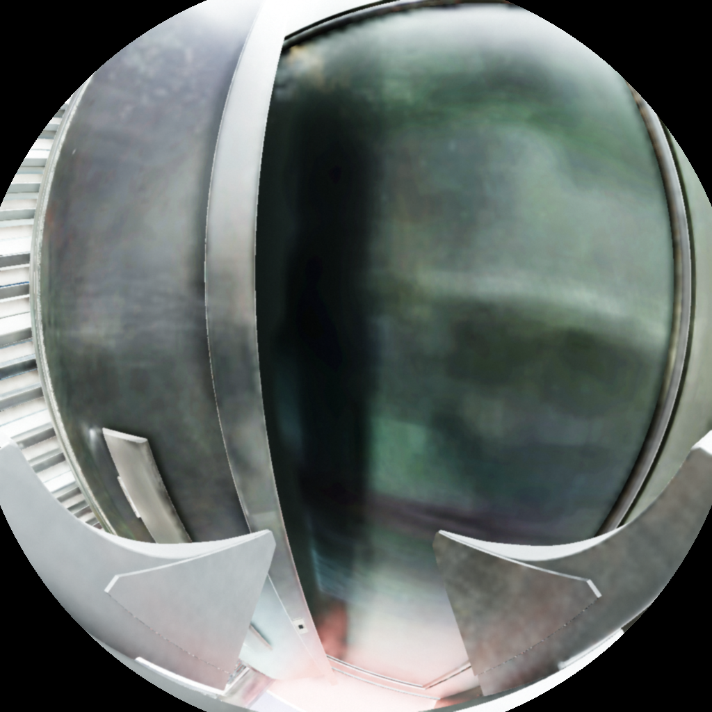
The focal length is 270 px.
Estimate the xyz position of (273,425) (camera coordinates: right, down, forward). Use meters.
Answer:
(-0.069, 0.058, 0.210)

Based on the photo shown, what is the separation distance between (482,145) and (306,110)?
0.438ft

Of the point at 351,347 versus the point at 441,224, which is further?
the point at 351,347

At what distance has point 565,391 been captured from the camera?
11.2cm

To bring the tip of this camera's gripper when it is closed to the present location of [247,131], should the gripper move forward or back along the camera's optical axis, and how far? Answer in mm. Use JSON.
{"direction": "back", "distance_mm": 18}

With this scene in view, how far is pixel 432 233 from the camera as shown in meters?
0.13

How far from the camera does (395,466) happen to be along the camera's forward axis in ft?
0.55

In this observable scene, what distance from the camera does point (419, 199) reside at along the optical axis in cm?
12.6

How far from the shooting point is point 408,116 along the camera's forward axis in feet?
0.37

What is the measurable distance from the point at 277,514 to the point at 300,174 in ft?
0.72

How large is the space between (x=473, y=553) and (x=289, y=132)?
0.867ft

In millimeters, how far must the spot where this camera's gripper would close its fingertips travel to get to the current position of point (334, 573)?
213

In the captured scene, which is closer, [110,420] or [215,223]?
[215,223]

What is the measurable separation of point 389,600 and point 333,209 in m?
0.38

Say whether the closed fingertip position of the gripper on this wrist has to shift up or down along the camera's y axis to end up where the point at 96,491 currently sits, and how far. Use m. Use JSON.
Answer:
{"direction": "down", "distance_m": 0.034}

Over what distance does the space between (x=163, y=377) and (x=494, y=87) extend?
0.890 feet

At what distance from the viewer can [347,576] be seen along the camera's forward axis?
0.22 m

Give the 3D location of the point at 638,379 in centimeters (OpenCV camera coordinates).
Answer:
(15.9, 1.3, 8.8)

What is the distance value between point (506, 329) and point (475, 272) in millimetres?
34

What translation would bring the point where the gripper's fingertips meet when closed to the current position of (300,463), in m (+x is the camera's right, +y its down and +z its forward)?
(-0.045, 0.006, 0.107)

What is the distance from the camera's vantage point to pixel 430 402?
5.83 inches

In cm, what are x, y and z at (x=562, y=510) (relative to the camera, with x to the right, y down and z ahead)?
(13.9, 10.3, 11.9)

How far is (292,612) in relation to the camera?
157 mm

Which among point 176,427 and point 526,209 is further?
point 176,427

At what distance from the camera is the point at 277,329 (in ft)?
0.61
